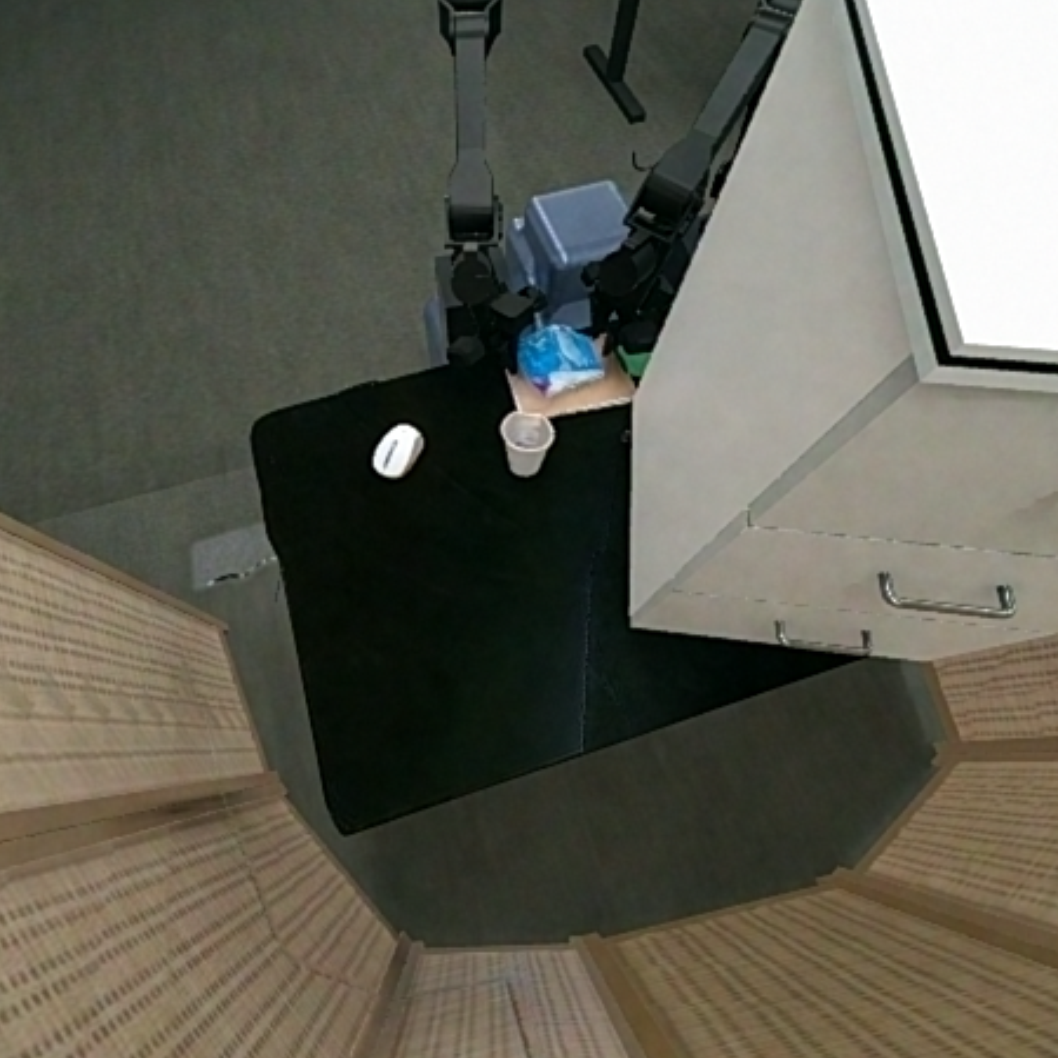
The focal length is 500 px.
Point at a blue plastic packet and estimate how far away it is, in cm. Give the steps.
Location: (546, 349)
Opposite edges: (526, 373), (591, 344)
Span in the image = √((591 - 526)² + (373 - 344)²) = 71 px
Physical span ≈ 12.6 cm
Distance from the camera = focal length · physical span / span in the image = 500 · 12.6 / 71 = 88.7 cm
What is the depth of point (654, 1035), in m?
0.780
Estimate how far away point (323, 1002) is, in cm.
77.8
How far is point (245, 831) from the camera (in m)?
1.009
